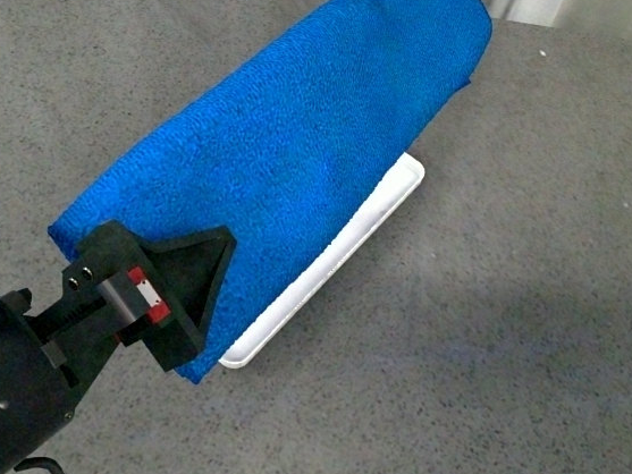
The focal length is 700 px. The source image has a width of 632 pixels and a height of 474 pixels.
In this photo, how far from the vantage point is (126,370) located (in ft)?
1.515

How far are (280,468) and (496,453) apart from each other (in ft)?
0.481

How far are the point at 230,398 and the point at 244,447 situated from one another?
0.034 metres

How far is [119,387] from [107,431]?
1.18 inches

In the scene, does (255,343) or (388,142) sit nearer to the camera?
(388,142)

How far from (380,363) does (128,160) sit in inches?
9.20

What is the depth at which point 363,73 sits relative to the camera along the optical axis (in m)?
0.433

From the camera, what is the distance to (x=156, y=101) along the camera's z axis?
0.596m

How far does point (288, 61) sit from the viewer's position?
1.303 feet

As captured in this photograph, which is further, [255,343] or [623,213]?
[623,213]

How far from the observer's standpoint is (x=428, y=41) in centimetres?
47.2

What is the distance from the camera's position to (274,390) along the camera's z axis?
1.532 ft

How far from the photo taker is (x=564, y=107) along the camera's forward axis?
66.2cm

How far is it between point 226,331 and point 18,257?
0.695 feet

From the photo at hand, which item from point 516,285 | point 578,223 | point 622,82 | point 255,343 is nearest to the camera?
point 255,343

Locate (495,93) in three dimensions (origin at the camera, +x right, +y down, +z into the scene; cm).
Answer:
(17.0, -13.6, 65.9)

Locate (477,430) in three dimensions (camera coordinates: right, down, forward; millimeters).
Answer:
(111, 133, 470)

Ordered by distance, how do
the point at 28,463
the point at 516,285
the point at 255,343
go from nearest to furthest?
the point at 28,463
the point at 255,343
the point at 516,285

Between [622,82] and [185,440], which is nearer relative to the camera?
[185,440]

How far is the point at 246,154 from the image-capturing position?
379mm

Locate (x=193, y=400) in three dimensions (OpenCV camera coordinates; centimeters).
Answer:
(-8.0, 10.8, 45.6)

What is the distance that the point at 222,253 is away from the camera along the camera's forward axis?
32.1cm

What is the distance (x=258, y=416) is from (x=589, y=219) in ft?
1.084
